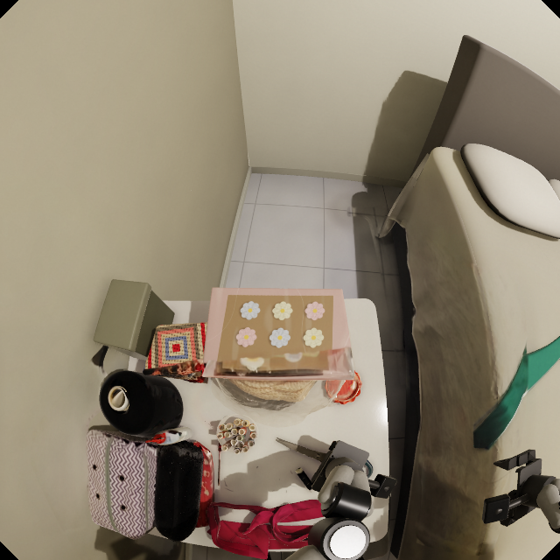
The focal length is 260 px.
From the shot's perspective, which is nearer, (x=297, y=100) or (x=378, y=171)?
(x=297, y=100)

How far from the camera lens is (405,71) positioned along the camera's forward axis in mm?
1034

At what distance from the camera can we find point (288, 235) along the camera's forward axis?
1.617 metres

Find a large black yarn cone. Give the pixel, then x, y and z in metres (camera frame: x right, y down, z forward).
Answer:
[131,392], at (-0.251, 0.190, 0.370)

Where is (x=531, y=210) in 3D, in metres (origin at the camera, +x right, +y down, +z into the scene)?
(0.905, -0.250, 0.618)

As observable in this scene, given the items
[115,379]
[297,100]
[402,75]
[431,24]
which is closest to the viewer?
[115,379]

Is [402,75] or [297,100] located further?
[297,100]

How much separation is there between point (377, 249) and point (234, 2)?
167.0 cm

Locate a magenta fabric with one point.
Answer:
[252,535]

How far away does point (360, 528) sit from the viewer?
0.656 ft

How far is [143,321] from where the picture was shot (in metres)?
0.456

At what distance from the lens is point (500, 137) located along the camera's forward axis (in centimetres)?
80.0

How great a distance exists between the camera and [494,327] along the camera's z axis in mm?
553

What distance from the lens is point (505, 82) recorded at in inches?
22.30

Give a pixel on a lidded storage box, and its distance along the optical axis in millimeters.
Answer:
(119, 300), 447 millimeters

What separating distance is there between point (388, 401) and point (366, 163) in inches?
60.96

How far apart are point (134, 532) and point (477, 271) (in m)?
1.066

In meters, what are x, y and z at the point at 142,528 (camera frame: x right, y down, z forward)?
(-0.257, 0.463, 0.286)

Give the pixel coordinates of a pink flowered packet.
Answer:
(288, 340)

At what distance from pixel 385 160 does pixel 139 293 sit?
5.895 feet

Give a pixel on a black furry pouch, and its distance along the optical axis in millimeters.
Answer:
[180,487], 345 millimeters

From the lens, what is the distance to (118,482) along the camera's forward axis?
31.8 centimetres
